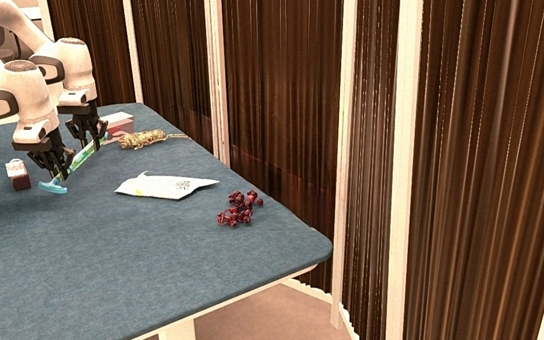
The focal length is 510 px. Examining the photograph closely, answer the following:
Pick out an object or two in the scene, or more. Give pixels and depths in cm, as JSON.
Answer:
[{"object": "dark brown juice bottle", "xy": [15, 168], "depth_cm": 152.1}, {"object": "white snack bag", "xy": [168, 185], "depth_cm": 144.4}]

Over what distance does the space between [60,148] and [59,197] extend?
0.163 metres

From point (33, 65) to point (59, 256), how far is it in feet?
1.541

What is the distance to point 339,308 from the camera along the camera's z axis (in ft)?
6.247

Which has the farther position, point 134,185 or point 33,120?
point 134,185

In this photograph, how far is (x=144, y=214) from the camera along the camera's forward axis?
1346 millimetres

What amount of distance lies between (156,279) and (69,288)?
180 mm

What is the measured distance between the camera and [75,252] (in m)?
1.185

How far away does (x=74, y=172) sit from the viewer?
5.248ft

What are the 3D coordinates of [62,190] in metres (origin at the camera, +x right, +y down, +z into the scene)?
(-0.563, 0.056, 1.365)

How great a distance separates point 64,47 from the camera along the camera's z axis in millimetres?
1455

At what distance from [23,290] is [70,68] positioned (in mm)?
691

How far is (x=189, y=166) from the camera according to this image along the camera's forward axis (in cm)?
162.6

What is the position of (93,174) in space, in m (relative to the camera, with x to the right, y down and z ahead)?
(-0.556, 0.014, 1.582)

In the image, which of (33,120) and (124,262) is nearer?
(124,262)

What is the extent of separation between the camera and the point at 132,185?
1.446 meters

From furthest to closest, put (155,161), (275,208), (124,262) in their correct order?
(155,161) → (275,208) → (124,262)

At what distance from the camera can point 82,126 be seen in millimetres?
1586
